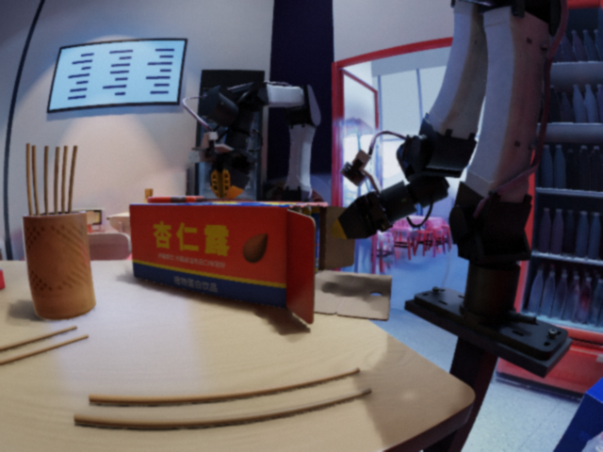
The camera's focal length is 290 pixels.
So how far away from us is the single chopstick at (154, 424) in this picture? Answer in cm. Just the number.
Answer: 13.8
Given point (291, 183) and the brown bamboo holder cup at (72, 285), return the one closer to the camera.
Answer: brown bamboo holder cup at (72, 285)
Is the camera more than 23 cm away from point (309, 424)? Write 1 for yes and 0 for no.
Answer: 0
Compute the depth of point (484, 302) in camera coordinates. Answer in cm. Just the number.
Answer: 24.6
